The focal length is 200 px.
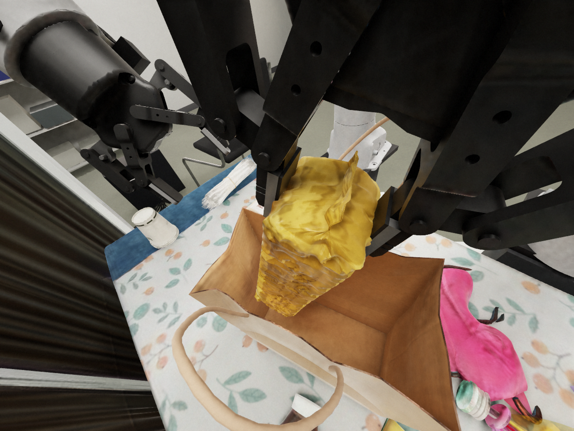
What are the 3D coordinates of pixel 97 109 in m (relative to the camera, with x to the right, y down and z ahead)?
(-0.187, -0.104, 0.198)

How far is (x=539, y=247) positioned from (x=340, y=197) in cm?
54.5

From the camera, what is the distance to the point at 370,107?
50 millimetres

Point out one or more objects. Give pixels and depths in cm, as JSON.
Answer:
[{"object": "yellow-brown rectangular block", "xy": [345, 197], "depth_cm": 7.4}, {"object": "white cup", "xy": [144, 221], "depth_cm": 48.5}]

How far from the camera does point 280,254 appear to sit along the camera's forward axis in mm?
101

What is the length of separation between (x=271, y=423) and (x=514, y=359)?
0.347m

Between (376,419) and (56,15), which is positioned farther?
(376,419)

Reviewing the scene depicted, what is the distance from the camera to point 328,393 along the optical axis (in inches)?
12.18

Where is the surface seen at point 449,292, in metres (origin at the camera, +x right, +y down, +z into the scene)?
(0.284, 0.134, 0.351)

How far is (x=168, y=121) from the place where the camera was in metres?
0.213

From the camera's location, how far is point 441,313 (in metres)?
0.335

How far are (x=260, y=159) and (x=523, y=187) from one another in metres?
0.088

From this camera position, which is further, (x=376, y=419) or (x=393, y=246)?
(x=376, y=419)

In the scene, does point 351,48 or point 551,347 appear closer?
point 351,48

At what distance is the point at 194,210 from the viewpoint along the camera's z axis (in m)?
0.629

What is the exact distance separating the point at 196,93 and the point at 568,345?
22.26 inches

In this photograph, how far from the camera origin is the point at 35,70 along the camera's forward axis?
0.165 metres

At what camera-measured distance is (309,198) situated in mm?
87
